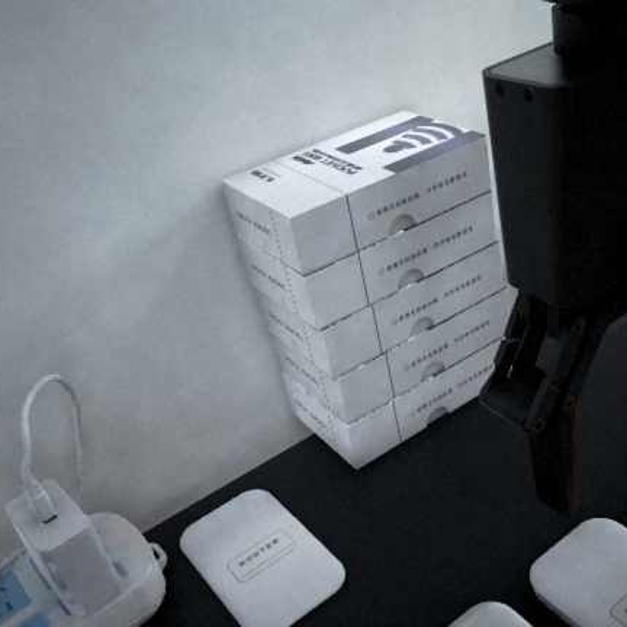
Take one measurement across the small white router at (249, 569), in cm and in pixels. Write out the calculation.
Real size ≈ 6.3 cm
Edge pixels: (217, 595), (304, 526)
Apparent size = sqrt((304 - 217)^2 + (595 - 526)^2) = 111 px
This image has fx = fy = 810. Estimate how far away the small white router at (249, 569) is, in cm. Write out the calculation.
Distance from the camera = focal length * real size / apparent size = 810 * 6.3 / 111 = 46.0 cm
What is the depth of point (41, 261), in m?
0.445
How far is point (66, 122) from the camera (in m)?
0.427
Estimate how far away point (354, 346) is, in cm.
48.9
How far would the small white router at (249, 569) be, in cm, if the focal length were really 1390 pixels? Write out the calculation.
Distance from the camera = focal length * real size / apparent size = 1390 * 6.3 / 111 = 78.9 cm
